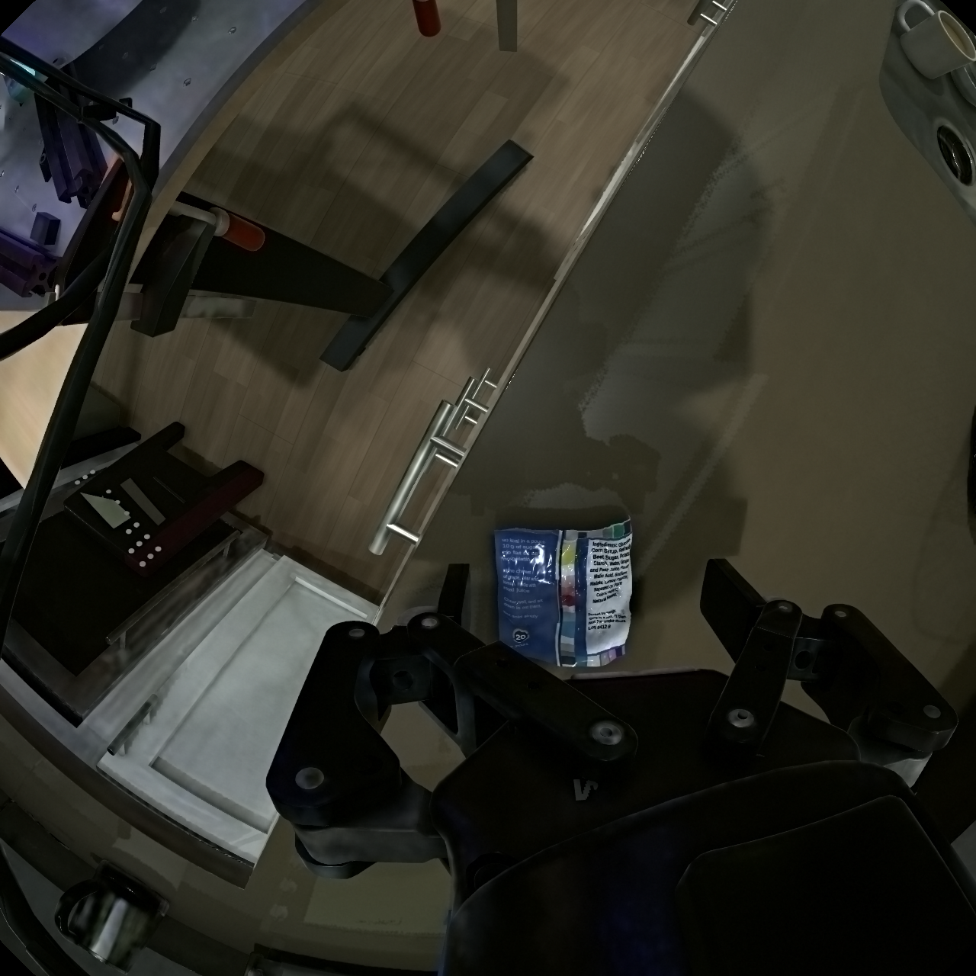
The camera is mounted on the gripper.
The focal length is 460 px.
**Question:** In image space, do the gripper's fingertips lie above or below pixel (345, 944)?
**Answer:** above

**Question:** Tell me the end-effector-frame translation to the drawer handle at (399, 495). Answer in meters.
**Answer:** left 0.11; down 0.02; forward 0.15

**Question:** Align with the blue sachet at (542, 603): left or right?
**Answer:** left

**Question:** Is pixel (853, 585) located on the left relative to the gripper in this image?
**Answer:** no

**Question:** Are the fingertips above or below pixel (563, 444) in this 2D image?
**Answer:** below

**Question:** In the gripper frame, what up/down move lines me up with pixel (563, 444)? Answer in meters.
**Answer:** up 0.04

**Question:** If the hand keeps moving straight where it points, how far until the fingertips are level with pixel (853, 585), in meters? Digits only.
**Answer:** 0.04

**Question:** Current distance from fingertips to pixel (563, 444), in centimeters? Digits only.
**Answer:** 6

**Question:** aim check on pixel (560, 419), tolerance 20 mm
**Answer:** no

